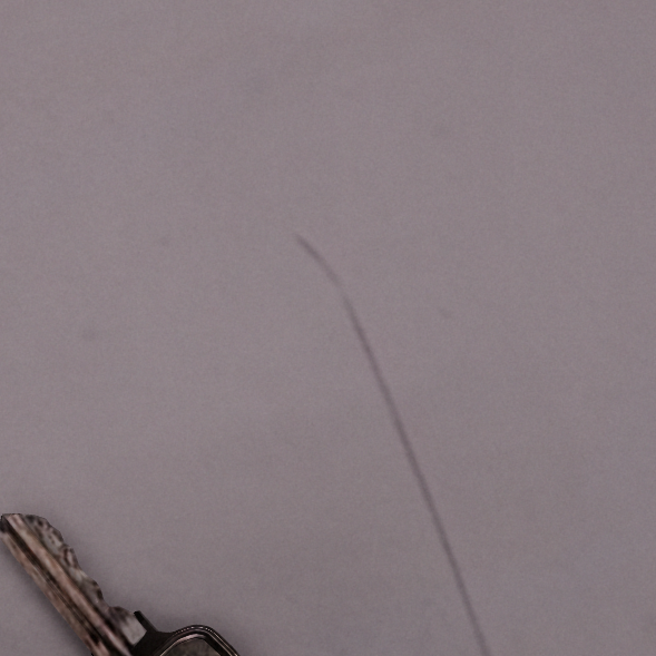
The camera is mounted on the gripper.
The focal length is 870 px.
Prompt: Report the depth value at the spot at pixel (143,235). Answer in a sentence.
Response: The photo places the spot at pixel (143,235) at a depth of 16.1 cm.

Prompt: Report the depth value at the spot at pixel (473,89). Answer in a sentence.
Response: The photo places the spot at pixel (473,89) at a depth of 17.9 cm.

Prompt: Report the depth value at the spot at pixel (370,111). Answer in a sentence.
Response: The photo places the spot at pixel (370,111) at a depth of 17.6 cm.

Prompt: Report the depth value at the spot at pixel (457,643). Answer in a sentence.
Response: The photo places the spot at pixel (457,643) at a depth of 13.0 cm.

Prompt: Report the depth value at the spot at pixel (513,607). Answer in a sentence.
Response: The photo places the spot at pixel (513,607) at a depth of 13.3 cm.

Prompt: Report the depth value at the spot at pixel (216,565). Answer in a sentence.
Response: The photo places the spot at pixel (216,565) at a depth of 13.4 cm.

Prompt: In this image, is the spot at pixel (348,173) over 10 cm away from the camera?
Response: Yes

